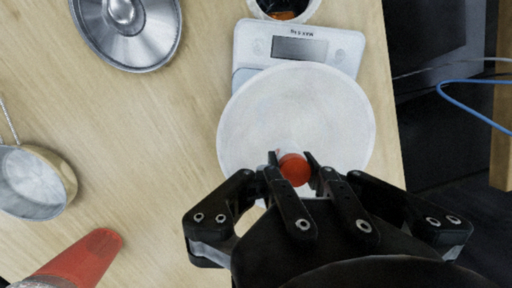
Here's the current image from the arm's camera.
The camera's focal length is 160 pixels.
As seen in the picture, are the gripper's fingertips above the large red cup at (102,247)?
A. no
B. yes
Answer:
B
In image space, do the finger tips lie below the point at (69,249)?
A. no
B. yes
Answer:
A
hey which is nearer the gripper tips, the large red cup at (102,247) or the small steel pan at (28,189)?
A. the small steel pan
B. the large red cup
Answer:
B
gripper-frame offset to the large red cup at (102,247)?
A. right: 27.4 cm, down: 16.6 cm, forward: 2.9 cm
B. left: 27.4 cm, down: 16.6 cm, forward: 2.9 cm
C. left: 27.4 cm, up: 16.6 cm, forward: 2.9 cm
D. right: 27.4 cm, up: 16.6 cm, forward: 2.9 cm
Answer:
B
